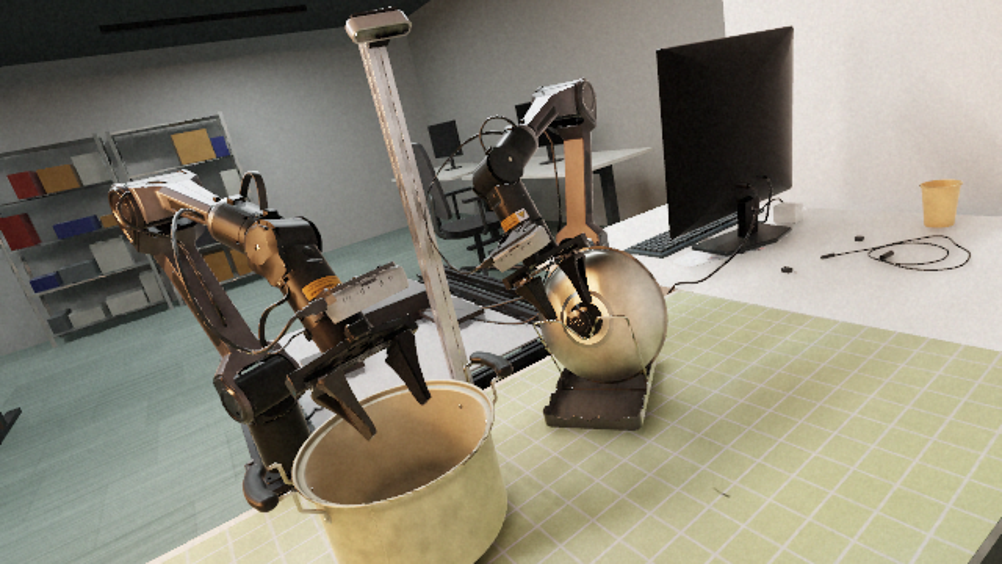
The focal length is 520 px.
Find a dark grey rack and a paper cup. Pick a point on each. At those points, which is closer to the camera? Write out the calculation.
Dark grey rack: pixel (608, 409), depth ≈ 75.1 cm
Paper cup: pixel (937, 215), depth ≈ 113.3 cm
Comparison: 75.1 < 113.3
Closer to the camera: dark grey rack
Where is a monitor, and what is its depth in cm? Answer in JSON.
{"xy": [735, 124], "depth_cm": 124.3}
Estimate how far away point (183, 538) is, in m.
1.878
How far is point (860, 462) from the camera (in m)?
0.563
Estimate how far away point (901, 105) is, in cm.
143.6
